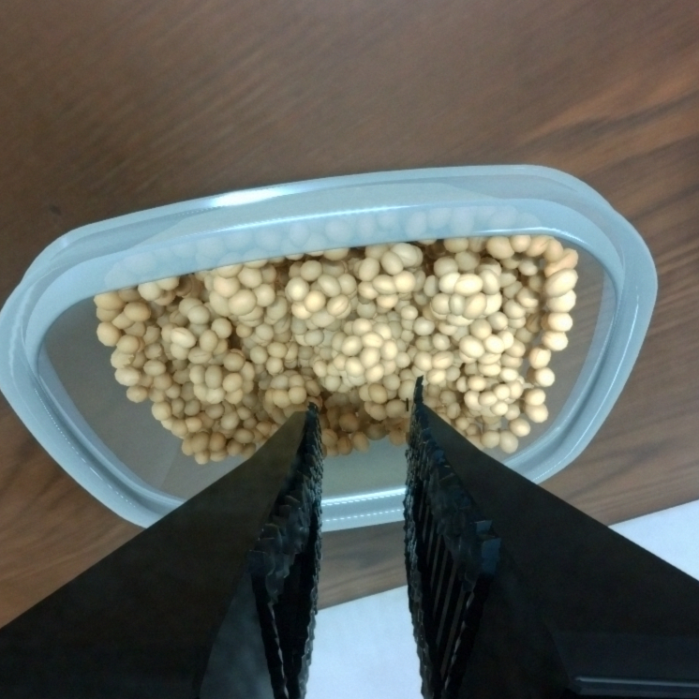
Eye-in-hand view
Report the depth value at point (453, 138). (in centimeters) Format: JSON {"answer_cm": 13.7}
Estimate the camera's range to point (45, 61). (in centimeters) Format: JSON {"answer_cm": 11.3}
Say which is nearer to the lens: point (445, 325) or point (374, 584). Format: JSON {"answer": "point (445, 325)"}
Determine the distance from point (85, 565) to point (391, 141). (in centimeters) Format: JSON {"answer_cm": 36.6}
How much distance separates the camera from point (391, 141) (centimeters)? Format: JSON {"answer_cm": 13.5}
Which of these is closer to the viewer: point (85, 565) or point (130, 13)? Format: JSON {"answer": "point (130, 13)"}
